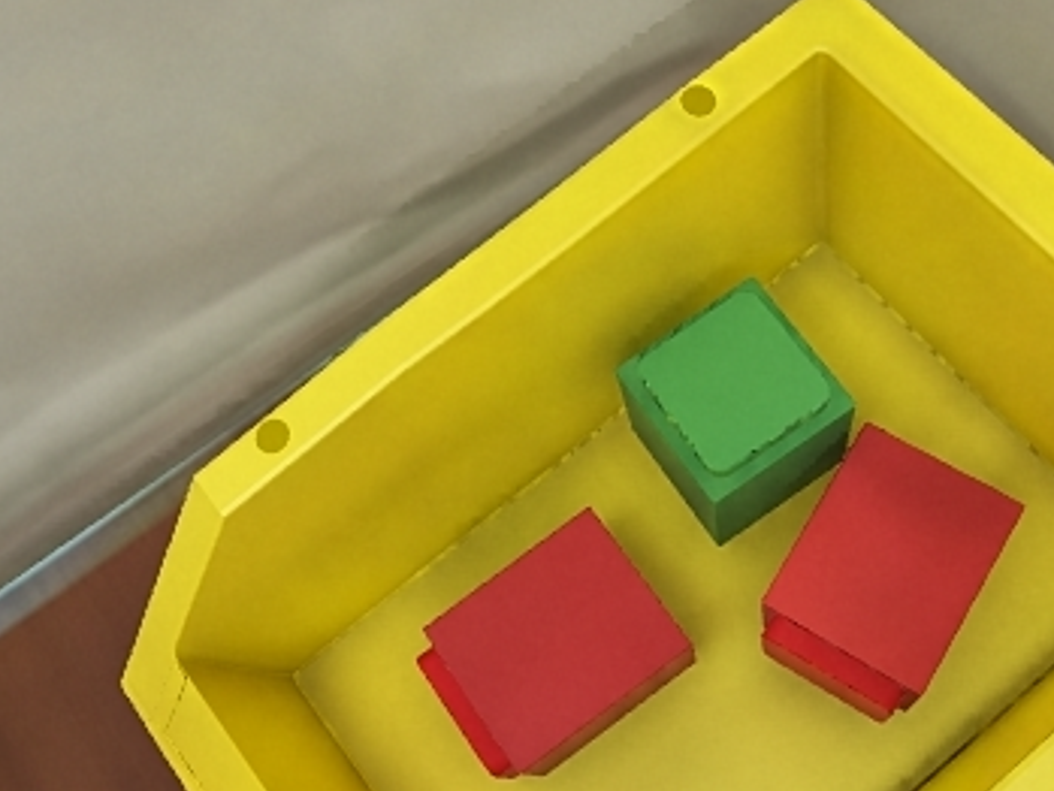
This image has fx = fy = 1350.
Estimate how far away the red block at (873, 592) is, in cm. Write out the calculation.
Real size ≈ 4.7 cm
Edges: (819, 687), (948, 462)
Size in the image = √((948 - 819)² + (687 - 462)²) = 259 px
Distance = focal length · real size / size in the image = 1350 · 4.7 / 259 = 24.5 cm
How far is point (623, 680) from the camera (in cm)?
23.5
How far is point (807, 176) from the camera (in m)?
0.257
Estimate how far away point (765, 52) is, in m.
0.220
